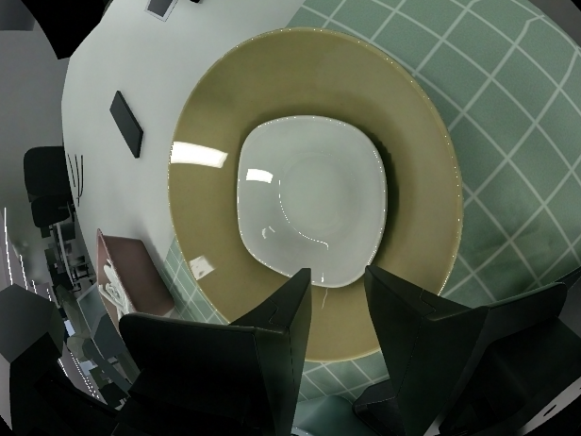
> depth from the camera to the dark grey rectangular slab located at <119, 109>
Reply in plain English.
Approximately 42.7 centimeters.
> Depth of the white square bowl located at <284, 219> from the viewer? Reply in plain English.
Its depth is about 22.2 centimeters.
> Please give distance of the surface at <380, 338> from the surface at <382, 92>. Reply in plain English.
About 11.7 centimeters.
